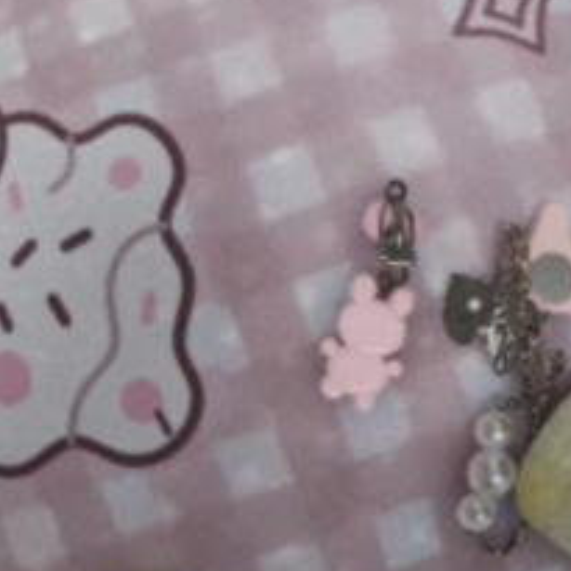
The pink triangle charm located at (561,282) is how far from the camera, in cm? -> 11.0 centimetres.
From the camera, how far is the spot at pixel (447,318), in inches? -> 4.5 inches.
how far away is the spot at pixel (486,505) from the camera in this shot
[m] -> 0.106 metres.
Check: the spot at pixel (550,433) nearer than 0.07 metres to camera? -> No.
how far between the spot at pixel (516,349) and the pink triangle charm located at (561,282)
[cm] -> 1.7 centimetres.
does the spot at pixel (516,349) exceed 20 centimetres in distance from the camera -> No.
